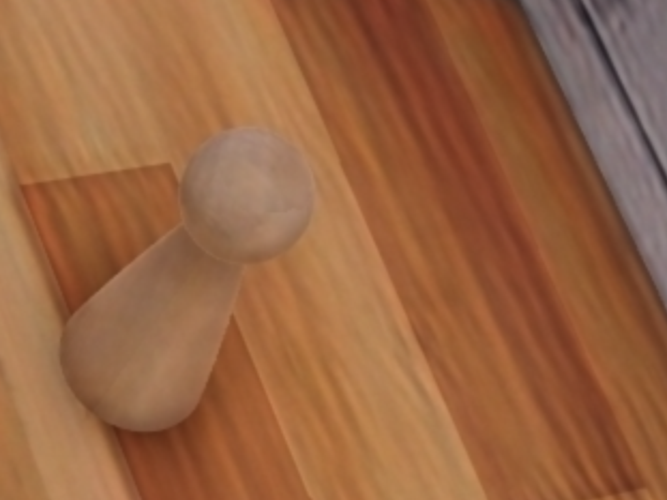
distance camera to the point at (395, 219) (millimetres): 568
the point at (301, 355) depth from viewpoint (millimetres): 546
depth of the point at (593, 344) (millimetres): 570
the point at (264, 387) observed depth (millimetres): 540
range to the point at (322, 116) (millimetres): 573
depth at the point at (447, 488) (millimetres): 543
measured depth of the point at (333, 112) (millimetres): 575
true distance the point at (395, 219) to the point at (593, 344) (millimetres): 39
